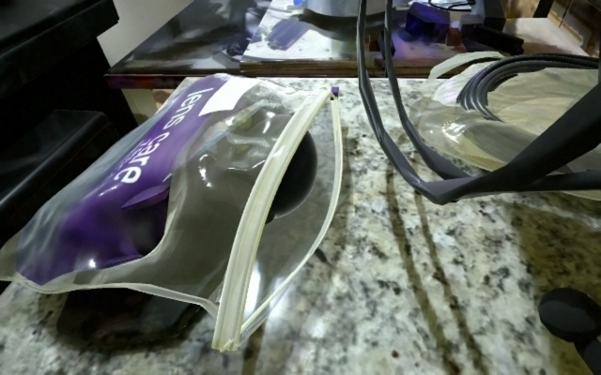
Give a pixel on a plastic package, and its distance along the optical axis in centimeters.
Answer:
(171, 244), 15.3 centimeters

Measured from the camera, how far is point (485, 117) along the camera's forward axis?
232 mm

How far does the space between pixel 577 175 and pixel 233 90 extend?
0.576ft

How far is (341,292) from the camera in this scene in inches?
7.16

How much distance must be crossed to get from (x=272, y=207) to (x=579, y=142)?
14.1 cm

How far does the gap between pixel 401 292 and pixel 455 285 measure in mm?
29

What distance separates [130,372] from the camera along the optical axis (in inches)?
6.30

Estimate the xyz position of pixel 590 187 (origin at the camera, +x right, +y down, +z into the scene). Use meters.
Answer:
(0.072, 0.000, 0.085)

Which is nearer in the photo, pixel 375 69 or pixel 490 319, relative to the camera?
pixel 490 319

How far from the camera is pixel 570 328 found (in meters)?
0.07

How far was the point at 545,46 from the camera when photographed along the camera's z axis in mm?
507

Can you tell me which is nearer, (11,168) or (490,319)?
(490,319)

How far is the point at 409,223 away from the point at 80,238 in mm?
183

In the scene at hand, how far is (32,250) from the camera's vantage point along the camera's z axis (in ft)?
0.59

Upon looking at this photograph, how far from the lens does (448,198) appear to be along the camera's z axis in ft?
0.31

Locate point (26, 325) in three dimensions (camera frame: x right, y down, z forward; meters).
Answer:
(-0.146, 0.074, 0.181)

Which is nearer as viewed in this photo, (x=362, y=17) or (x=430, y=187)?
(x=430, y=187)

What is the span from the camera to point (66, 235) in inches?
6.67
